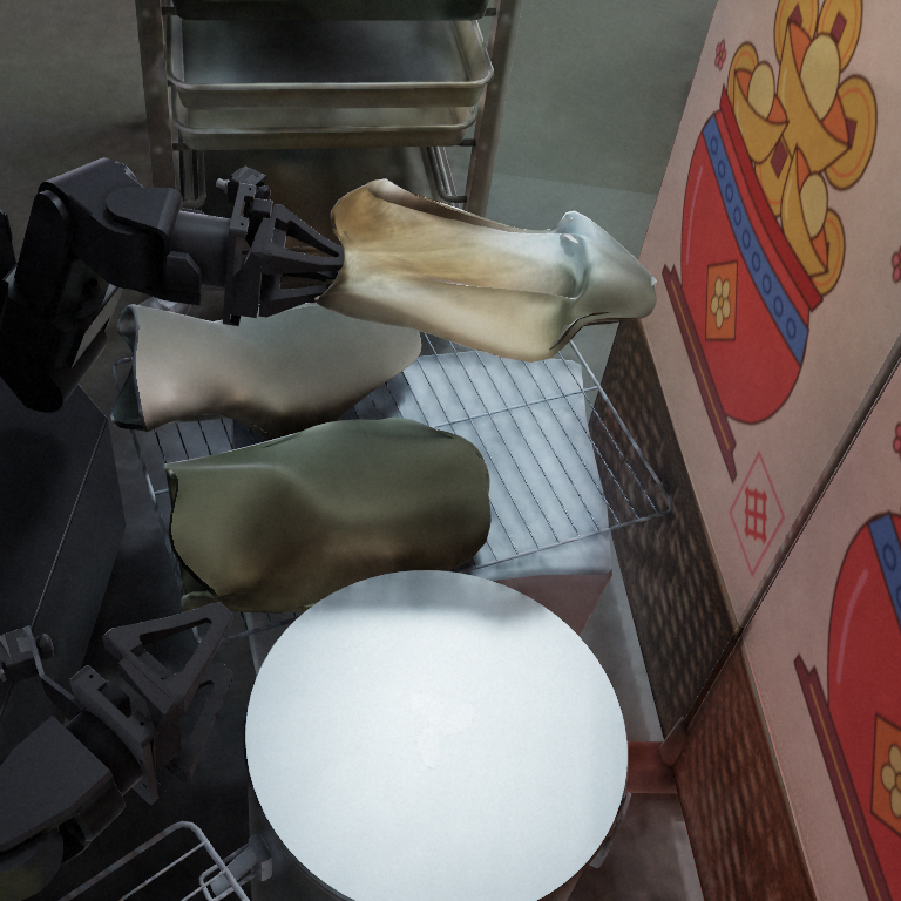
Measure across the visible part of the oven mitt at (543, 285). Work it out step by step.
True size: about 26.4 cm
Opposite edges: (343, 252), (655, 304)
Size in the image = sqrt((655 - 343)^2 + (304 - 252)^2) = 316 px
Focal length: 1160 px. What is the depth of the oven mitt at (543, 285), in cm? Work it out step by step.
Depth = focal length * true size / size in the image = 1160 * 26.4 / 316 = 96.9 cm
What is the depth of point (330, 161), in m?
1.820
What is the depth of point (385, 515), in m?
1.198
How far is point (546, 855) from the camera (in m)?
0.920
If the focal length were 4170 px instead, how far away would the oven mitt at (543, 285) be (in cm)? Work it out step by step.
Depth = focal length * true size / size in the image = 4170 * 26.4 / 316 = 348.4 cm
